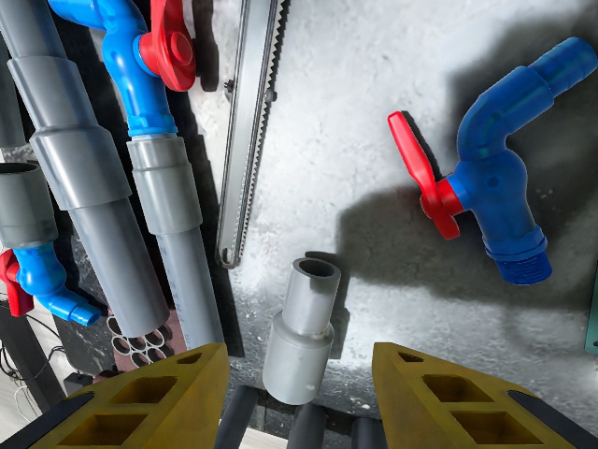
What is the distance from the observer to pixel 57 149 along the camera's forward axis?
15.0 cm

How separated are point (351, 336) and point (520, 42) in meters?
0.189

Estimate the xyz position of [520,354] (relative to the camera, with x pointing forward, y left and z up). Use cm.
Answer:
(17.1, -14.1, -8.3)

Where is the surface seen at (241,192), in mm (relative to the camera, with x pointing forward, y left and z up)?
(170, 36, 20)

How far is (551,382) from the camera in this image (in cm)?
17.2

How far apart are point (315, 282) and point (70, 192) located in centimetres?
15.2

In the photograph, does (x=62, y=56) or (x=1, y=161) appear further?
(x=1, y=161)

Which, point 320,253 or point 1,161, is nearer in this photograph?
point 320,253

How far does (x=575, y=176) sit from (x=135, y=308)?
26.9 cm

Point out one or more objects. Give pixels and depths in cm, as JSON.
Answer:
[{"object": "long gray pipe", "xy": [66, 134], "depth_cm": 15.0}, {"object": "hand saw", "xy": [246, 125], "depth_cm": 15.4}, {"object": "blue elbow tap", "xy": [486, 185], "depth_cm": 11.7}, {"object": "pipe tap assembly", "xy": [166, 50], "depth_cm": 12.7}, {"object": "gray pipe coupling", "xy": [285, 374], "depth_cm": 16.2}]

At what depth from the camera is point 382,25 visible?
129 mm

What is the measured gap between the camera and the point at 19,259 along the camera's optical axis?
0.208m

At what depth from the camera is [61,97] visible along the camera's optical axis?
150 mm

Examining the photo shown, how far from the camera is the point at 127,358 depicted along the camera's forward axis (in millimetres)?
260

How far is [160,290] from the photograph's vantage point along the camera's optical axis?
0.206 m

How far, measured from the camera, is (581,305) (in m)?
0.152

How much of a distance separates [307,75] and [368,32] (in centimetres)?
3.5

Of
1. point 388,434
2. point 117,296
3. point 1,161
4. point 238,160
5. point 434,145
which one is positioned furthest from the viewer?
point 1,161
